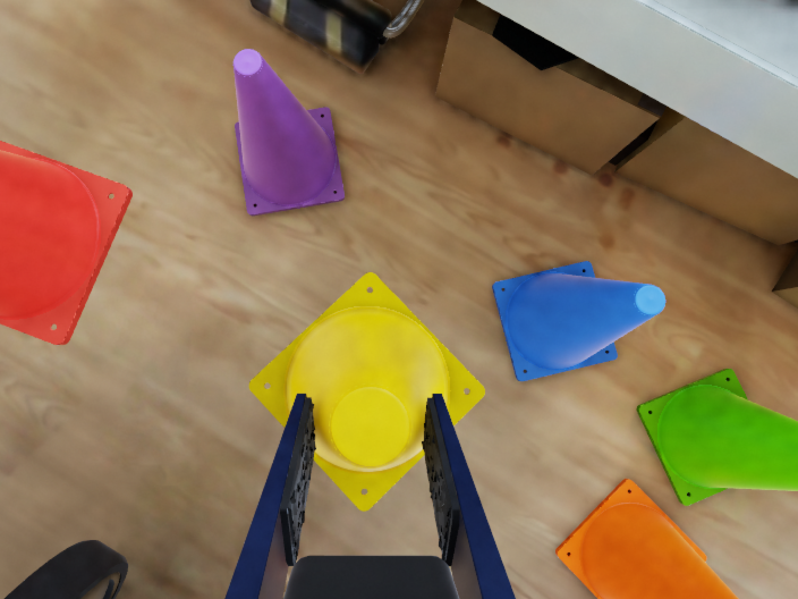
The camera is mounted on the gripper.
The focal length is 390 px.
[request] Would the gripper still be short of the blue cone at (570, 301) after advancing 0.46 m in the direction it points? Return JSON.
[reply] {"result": false}
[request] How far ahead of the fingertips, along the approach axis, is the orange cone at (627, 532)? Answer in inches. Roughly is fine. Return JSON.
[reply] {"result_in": 6}
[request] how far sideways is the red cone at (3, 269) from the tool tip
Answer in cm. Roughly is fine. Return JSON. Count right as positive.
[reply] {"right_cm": -23}
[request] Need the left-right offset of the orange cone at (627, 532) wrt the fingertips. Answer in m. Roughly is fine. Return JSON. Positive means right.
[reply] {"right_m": 0.29}
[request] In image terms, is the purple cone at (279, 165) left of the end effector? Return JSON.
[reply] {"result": true}
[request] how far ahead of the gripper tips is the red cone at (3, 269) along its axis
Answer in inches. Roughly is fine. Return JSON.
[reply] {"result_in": 4}
